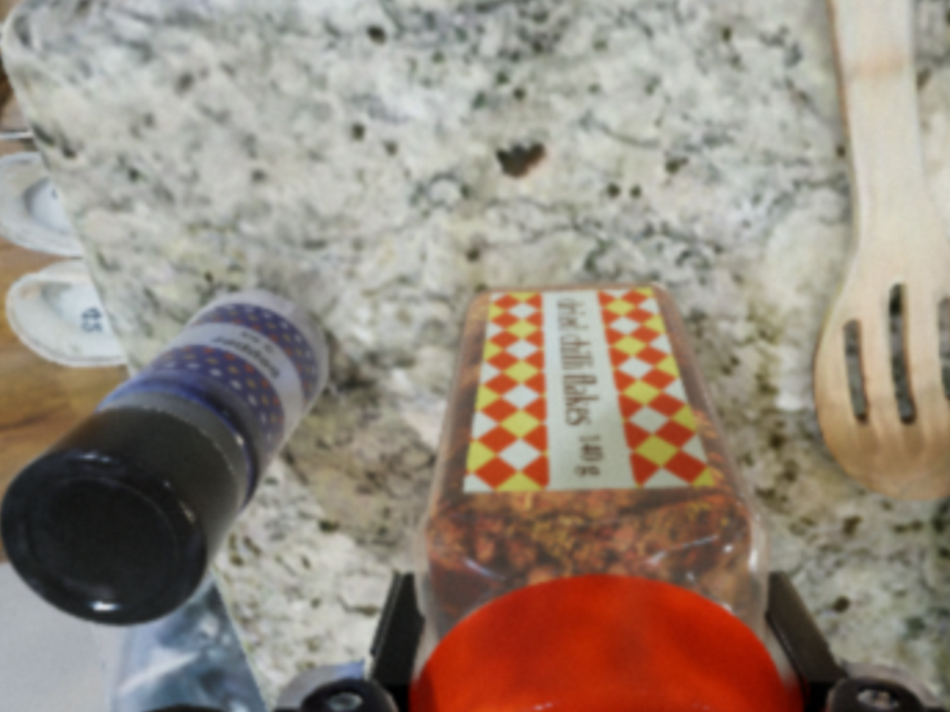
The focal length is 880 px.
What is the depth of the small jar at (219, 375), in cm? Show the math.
Actual size ≈ 4.1 cm
Opposite edges: (171, 341), (295, 429)
Size in the image = √((295 - 171)² + (429 - 341)²) = 152 px
Distance = focal length · actual size / size in the image = 880 · 4.1 / 152 = 23.7 cm
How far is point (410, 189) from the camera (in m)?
0.269
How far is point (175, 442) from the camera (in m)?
0.191
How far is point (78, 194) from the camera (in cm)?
27.1
